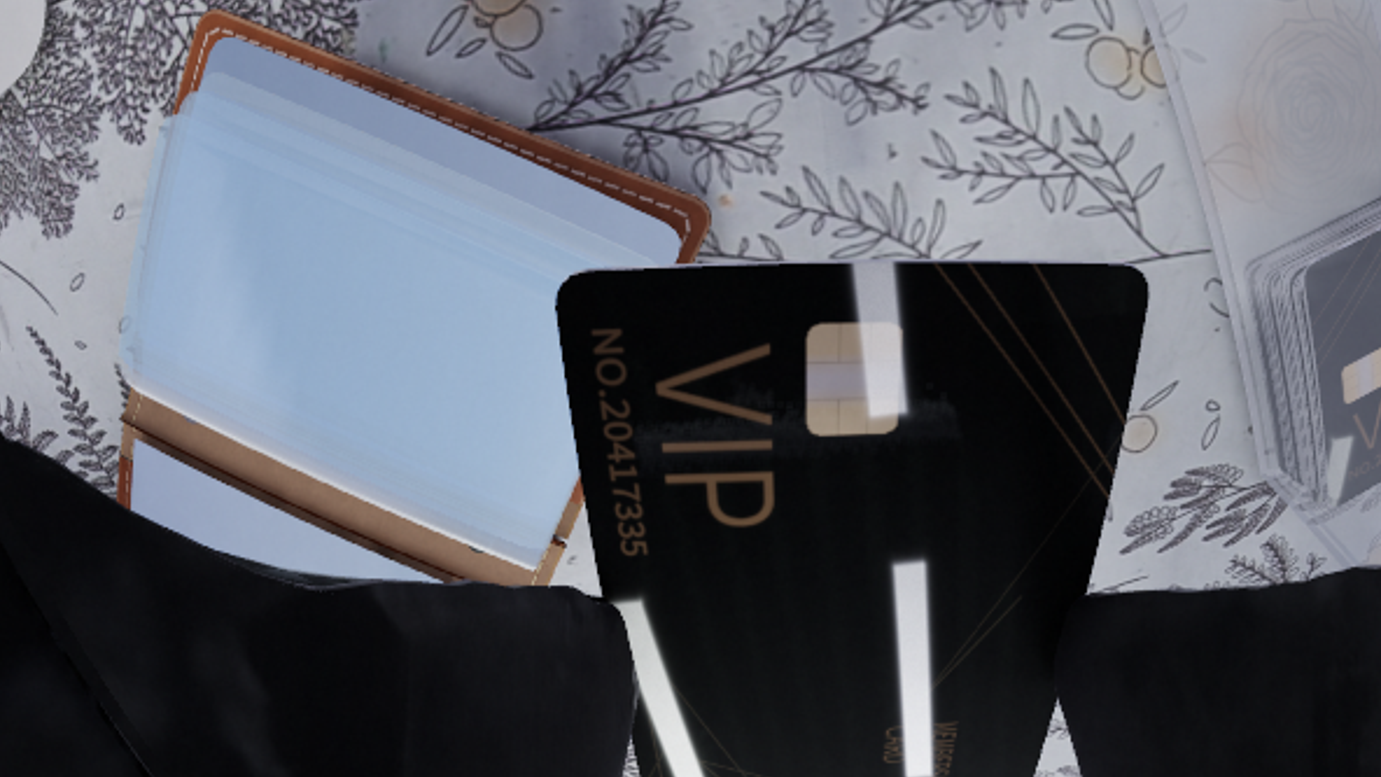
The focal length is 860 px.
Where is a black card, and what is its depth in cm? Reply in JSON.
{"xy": [892, 439], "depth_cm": 8.1}
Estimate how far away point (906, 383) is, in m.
0.08
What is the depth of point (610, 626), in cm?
8.5
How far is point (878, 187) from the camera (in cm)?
14.4
